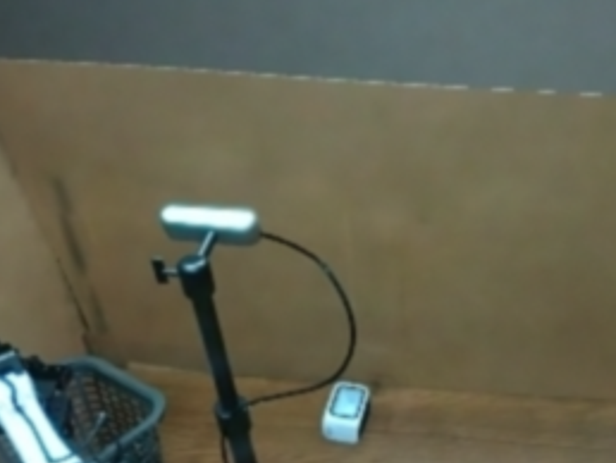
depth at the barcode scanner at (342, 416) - 156 cm.
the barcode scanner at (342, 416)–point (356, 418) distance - 4 cm.
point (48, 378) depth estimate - 123 cm.
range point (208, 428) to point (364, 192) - 71 cm.
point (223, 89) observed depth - 141 cm.
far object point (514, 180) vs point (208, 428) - Point (208, 428).
